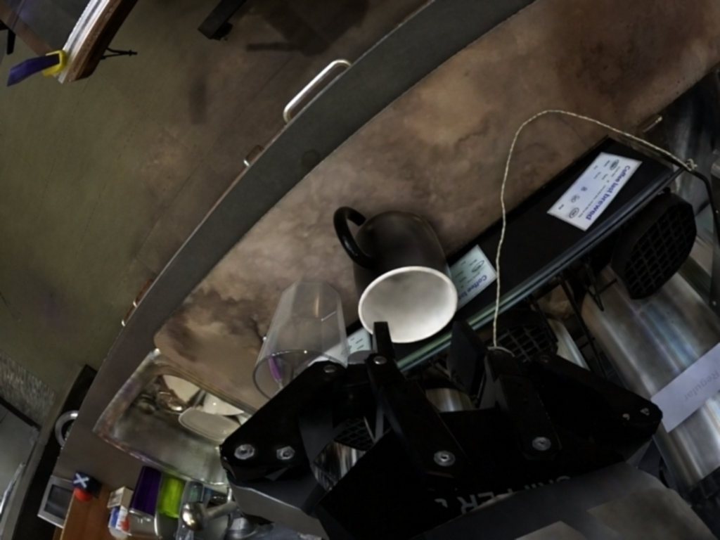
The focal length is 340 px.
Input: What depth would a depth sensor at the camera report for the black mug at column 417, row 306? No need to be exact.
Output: 32 centimetres.
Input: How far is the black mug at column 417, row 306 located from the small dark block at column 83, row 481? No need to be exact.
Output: 156 centimetres.
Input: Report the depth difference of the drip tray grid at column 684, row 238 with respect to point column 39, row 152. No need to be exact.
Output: -74 centimetres.
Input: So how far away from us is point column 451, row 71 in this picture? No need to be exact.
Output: 25 centimetres.
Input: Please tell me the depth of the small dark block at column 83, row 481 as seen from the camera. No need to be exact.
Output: 88 centimetres.
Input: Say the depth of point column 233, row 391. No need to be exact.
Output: 49 centimetres.
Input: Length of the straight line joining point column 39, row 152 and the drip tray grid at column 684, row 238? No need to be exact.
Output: 196 centimetres.
